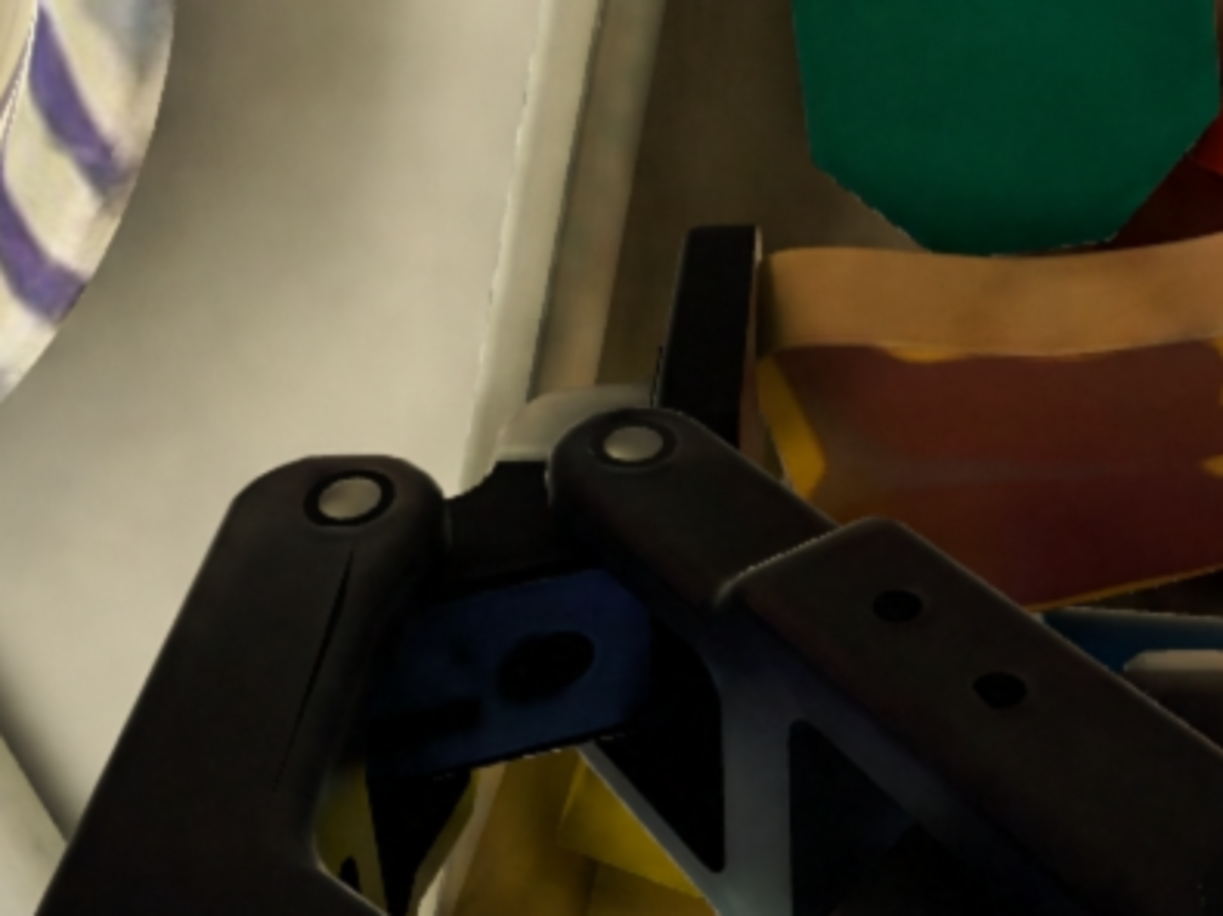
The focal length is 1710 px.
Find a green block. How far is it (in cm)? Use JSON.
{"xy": [1007, 35], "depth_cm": 15.4}
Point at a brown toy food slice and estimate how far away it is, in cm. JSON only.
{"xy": [1221, 440], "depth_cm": 16.4}
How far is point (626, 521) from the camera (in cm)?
11.0
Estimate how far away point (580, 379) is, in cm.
18.6
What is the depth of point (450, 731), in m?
0.12
